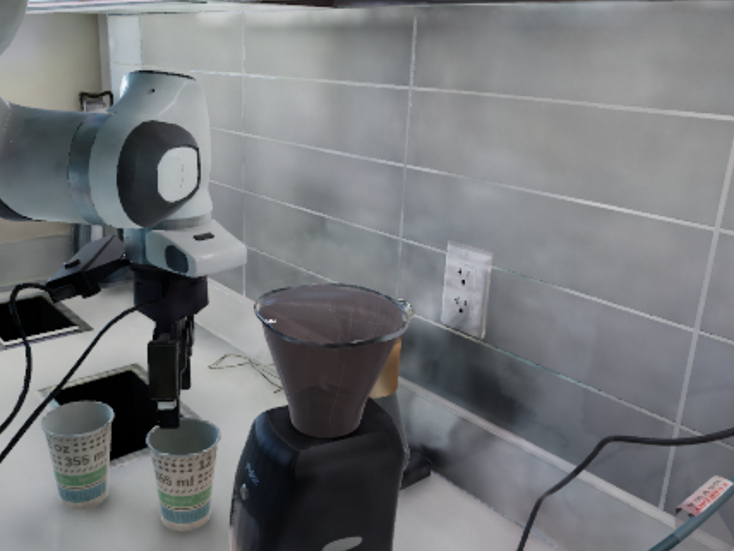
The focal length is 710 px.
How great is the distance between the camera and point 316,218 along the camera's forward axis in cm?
113.5

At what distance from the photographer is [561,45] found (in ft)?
2.529

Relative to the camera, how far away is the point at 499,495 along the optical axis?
924 mm

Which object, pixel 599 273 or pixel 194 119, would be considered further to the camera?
pixel 599 273

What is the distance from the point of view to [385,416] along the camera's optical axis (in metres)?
0.690

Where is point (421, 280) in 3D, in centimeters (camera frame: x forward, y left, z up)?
(98.6, -7.2, -0.7)

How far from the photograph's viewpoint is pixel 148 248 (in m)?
0.649

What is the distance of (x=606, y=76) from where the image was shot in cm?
74.2

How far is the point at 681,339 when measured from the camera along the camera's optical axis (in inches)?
28.88

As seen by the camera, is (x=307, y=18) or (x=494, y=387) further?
(x=307, y=18)

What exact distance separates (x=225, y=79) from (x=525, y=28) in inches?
25.08

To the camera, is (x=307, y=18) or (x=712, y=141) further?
(x=307, y=18)

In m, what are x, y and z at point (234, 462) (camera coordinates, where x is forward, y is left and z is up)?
(0.993, 0.189, -0.264)

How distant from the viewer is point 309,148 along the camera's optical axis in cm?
111.7

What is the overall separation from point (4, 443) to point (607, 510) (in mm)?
813

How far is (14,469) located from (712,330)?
0.870m

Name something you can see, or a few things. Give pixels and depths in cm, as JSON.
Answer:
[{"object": "patterned paper cup", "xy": [187, 474], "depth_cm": 81.4}, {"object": "power cable", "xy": [702, 532], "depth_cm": 63.4}, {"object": "translucent brown cone", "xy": [319, 321], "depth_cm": 60.2}, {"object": "coffee grinder", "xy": [343, 459], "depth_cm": 64.0}]

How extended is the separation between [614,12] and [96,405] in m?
0.757
